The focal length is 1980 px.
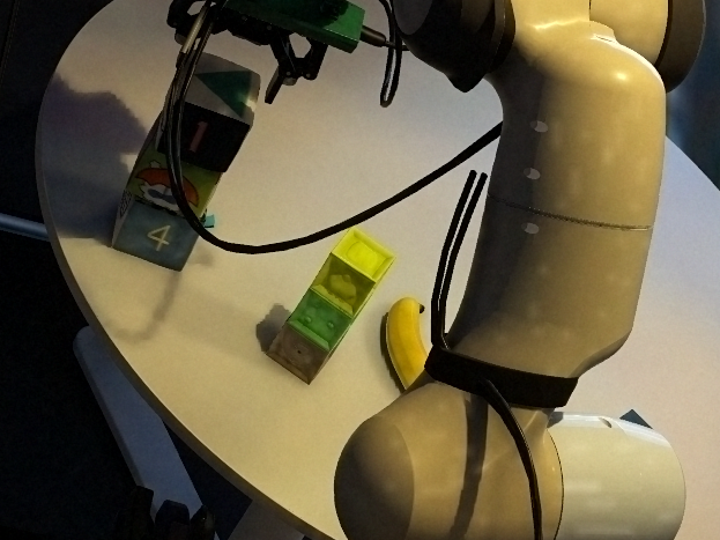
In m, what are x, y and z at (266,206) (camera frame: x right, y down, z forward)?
(-0.104, -0.070, 2.196)

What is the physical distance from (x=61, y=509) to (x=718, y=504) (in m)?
0.986

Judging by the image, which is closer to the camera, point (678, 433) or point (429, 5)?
point (429, 5)

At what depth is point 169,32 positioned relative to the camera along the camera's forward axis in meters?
2.336

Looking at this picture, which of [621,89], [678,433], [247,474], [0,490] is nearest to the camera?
[621,89]

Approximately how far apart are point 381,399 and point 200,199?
287 mm

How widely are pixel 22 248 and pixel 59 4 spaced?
0.443 metres

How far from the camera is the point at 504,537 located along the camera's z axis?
4.122ft

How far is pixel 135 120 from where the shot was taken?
2.198m

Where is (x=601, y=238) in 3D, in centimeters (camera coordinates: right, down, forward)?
(15.1, -1.9, 123.7)

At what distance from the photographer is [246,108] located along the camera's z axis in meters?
1.906

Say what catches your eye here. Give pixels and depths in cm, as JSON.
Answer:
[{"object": "green block", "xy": [328, 327], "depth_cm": 198.2}, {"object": "yellow-green block", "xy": [344, 263], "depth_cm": 193.4}, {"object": "grey block", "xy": [281, 350], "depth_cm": 202.5}, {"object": "soft cube", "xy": [149, 234], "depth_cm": 202.2}, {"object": "yellow banana", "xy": [403, 332], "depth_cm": 209.4}]

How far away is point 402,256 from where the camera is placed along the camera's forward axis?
7.350 feet

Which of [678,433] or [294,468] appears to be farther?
[678,433]

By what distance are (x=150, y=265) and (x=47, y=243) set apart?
1.070m

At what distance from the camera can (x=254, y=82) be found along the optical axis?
1.935 meters

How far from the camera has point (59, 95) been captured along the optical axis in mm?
2171

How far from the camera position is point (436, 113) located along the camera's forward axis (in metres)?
2.461
